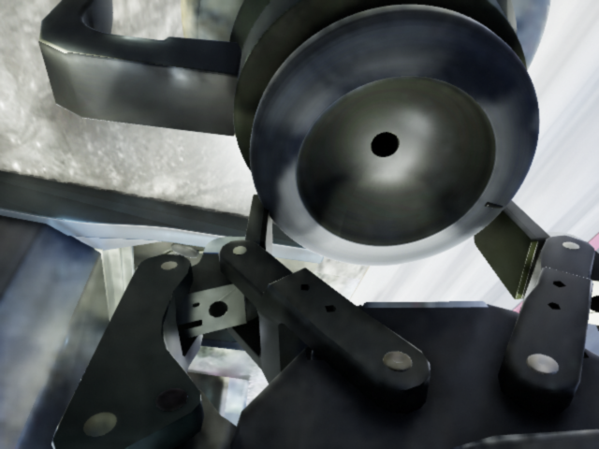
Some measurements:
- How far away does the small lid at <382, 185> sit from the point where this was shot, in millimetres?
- 156 millimetres
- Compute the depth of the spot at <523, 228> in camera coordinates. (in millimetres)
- 135 millimetres
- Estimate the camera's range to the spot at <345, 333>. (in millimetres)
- 85 millimetres
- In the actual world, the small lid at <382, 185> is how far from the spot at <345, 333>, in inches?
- 3.2 inches
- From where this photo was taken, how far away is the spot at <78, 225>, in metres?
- 0.373 metres
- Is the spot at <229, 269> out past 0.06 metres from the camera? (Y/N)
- Y
